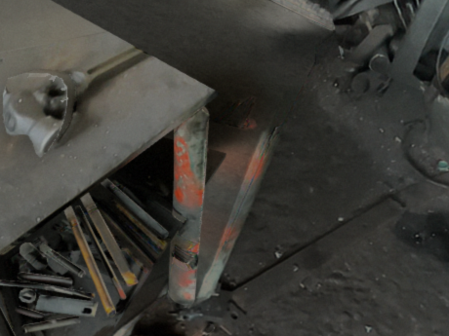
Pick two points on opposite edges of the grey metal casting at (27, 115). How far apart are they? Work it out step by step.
Actual size ≈ 8.1 cm
Edges: (2, 115), (65, 115)
Apparent size = 65 − 2 = 63 px
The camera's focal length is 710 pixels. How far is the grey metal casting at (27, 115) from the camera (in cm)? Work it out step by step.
Distance = focal length × actual size ÷ apparent size = 710 × 8.1 ÷ 63 = 91.3 cm
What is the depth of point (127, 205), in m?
1.22
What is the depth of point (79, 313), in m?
1.06
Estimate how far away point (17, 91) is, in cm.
96.2
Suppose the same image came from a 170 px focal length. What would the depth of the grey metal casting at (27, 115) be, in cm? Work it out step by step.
Distance = focal length × actual size ÷ apparent size = 170 × 8.1 ÷ 63 = 21.9 cm
